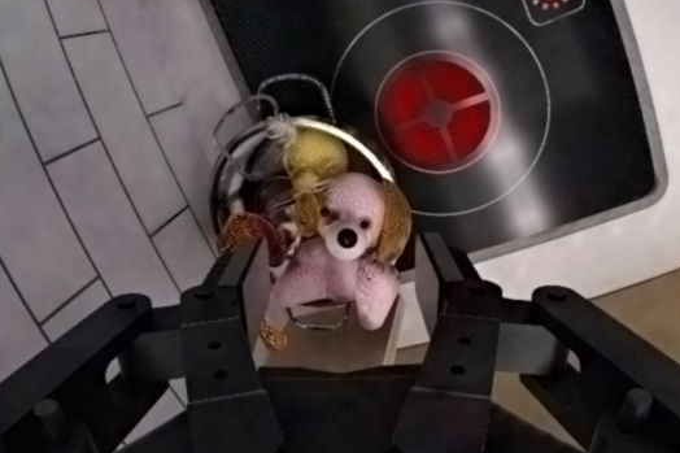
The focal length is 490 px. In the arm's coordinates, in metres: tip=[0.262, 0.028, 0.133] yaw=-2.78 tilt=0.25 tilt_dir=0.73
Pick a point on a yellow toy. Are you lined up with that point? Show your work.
Yellow toy: at (303, 159)
Where the gripper would land: (371, 206)
Gap right in the picture ≈ -0.031 m
Gap up in the picture ≈ 0.015 m
Picture right, in the arm's axes = (cos(yaw), sin(yaw)) = (cos(-2.78), sin(-2.78)) = (-0.935, -0.354)
Picture up, in the arm's axes = (-sin(yaw), cos(yaw)) = (0.354, -0.935)
Move = gap right × picture right + gap up × picture up = -0.031 × (-0.935, -0.354) + 0.015 × (0.354, -0.935) = (0.034, -0.003) m
New position = tip + move = (0.262, 0.028) + (0.034, -0.003) = (0.296, 0.025) m
Length of the move = √(0.034² + (-0.003)²) = 0.034 m
Lined up (within 0.02 m)? 0.034 ≥ 0.02, so no
